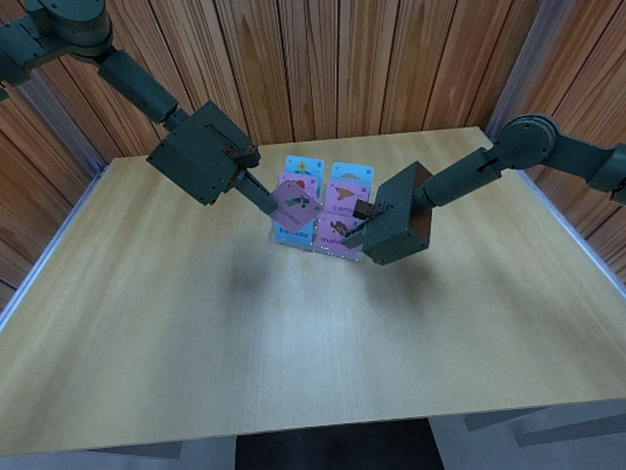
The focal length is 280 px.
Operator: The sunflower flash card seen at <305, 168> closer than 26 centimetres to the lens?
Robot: No
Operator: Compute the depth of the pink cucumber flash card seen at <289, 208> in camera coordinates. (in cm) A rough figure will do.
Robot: 46 centimetres
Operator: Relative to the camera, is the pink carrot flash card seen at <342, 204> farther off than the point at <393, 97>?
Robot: No
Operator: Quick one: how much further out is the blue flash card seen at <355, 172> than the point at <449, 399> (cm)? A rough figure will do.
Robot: 12 centimetres
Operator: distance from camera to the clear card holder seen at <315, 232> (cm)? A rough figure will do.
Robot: 58 centimetres
